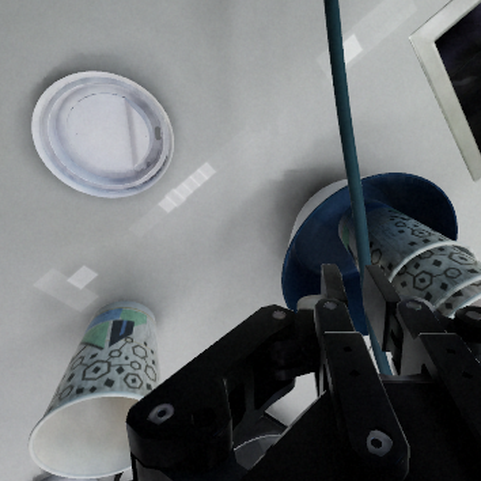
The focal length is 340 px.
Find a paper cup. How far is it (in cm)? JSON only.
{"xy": [114, 336], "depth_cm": 28.4}
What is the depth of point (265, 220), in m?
0.340
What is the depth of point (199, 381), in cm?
8.6
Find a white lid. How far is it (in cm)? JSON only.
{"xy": [79, 136], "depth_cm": 26.2}
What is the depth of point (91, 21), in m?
0.237
